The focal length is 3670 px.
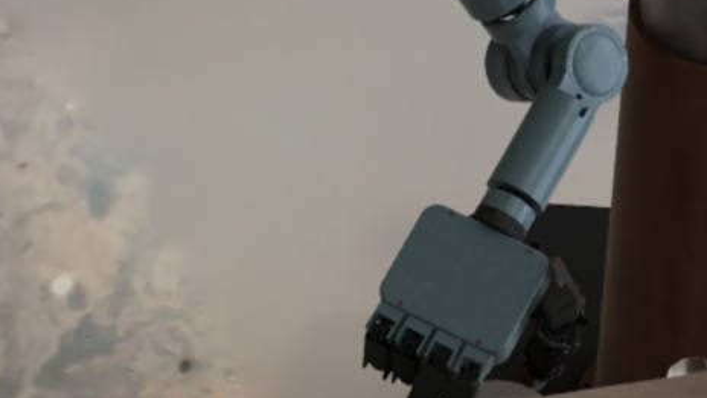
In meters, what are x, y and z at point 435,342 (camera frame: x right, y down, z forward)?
(0.061, 0.107, 2.750)

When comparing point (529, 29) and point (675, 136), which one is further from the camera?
point (675, 136)

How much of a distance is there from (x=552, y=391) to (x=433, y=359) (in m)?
0.822

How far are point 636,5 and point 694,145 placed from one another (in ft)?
0.436

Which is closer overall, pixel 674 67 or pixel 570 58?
pixel 570 58

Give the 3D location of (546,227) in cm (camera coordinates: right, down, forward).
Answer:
(19.7, 3.0, 375.6)

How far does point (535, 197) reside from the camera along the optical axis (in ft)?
9.130

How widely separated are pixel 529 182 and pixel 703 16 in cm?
36.4

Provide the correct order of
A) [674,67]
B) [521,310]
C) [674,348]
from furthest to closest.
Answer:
[674,348] → [674,67] → [521,310]

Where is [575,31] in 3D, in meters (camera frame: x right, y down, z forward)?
(0.170, -0.129, 2.824)

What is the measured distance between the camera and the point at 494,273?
9.066 ft

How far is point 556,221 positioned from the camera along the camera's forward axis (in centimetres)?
376.1

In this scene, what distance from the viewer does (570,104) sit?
2.802 m

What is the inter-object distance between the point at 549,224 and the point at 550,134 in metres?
0.969

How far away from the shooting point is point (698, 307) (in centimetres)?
334.9

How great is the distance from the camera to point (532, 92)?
2.857 metres

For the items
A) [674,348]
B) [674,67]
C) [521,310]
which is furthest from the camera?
[674,348]

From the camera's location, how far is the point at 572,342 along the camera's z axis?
2785 mm

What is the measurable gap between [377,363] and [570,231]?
3.236 feet

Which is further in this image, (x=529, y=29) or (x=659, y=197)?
(x=659, y=197)

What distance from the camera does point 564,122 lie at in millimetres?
2798

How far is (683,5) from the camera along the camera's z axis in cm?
307.8

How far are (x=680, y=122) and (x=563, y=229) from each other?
0.598 m
